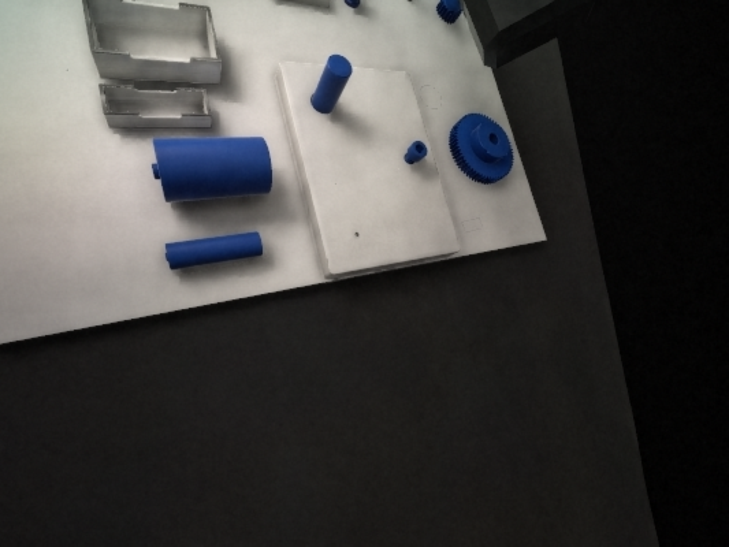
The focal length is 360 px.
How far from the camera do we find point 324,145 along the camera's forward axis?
9.60 inches

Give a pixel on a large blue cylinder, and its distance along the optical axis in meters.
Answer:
(175, 168), 0.185 meters

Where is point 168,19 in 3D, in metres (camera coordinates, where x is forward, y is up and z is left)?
(0.223, 0.156, 0.120)

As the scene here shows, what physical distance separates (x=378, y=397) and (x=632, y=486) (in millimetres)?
257

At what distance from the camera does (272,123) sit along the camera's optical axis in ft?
0.811

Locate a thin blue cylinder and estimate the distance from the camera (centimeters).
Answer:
(181, 255), 19.3 centimeters

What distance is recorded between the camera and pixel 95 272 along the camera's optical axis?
18.8 cm

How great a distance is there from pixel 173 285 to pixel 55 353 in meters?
0.062

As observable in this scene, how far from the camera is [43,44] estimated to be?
0.202 m

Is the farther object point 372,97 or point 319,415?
point 372,97

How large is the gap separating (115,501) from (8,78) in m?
0.225

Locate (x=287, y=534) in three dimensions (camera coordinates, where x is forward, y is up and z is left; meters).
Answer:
(0.203, -0.146, 0.043)

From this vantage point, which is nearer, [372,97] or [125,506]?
[125,506]

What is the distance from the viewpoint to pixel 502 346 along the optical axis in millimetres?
293

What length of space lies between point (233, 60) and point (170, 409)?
0.732ft

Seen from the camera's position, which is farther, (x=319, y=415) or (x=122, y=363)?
(x=319, y=415)

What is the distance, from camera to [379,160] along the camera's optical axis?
25.9 cm

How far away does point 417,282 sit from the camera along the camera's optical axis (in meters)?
0.274

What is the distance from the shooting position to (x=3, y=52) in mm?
193
